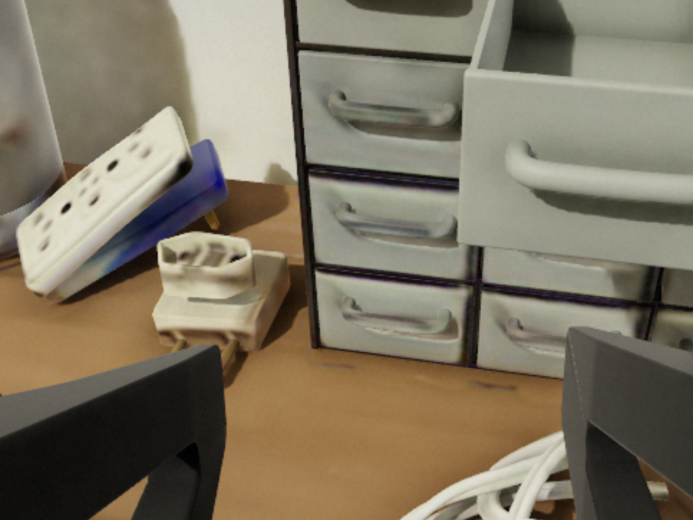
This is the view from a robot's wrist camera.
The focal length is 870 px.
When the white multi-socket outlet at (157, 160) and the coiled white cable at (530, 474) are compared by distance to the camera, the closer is the coiled white cable.
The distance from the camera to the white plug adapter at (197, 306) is 0.305 metres.
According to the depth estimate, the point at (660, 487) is 0.250 metres from the camera.
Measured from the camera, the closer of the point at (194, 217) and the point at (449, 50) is the point at (449, 50).
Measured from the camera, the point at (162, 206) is 0.344 metres away.
